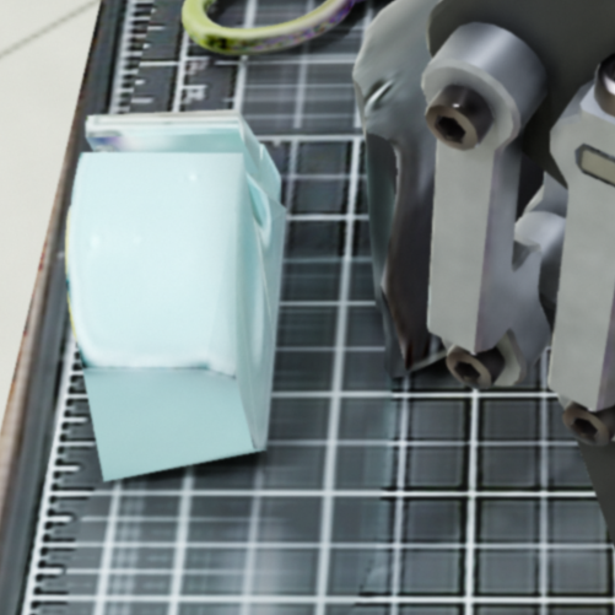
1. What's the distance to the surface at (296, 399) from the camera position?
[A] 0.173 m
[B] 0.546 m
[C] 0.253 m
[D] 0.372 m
B
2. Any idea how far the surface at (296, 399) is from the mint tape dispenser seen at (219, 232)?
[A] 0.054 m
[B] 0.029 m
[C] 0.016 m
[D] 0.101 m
A
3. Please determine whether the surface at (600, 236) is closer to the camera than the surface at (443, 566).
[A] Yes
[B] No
A
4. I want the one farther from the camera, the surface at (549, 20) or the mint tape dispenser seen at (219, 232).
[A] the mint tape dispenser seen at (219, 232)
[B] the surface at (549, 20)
A
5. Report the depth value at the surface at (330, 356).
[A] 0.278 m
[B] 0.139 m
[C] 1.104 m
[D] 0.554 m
D
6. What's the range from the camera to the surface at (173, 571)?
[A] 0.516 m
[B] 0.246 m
A
